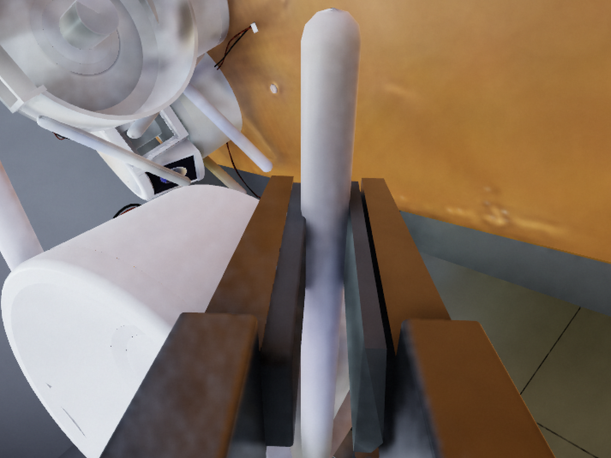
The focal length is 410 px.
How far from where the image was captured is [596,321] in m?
1.126

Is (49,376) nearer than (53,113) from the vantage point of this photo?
Yes

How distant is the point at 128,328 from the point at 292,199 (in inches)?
3.02

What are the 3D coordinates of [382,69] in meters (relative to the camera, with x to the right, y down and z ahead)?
(0.039, -0.080, 0.203)

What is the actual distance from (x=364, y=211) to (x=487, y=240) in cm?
136.3

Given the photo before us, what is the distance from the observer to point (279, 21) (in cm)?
24.0

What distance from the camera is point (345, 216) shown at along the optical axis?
6.4 centimetres

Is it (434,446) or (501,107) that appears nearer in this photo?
(434,446)

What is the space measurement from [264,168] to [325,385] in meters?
0.260

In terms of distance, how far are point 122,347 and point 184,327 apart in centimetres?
10.7

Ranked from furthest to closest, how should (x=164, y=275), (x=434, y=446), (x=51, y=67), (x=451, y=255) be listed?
1. (x=451, y=255)
2. (x=51, y=67)
3. (x=164, y=275)
4. (x=434, y=446)

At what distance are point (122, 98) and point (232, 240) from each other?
17.7 centimetres

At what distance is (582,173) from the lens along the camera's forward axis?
15.9cm

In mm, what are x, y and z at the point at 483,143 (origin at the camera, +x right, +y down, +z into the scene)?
(82, -39, 185)

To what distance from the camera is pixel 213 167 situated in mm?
415

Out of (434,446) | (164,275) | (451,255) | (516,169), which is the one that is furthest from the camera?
(451,255)

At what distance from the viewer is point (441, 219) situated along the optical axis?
24.2cm

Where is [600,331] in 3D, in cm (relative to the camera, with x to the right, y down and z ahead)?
(81.0, 28.3, 109.8)

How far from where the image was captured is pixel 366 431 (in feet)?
0.134

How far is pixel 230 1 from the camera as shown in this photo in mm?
264

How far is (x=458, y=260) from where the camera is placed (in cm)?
148.5

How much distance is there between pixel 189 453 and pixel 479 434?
18 millimetres

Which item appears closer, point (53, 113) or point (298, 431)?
point (298, 431)
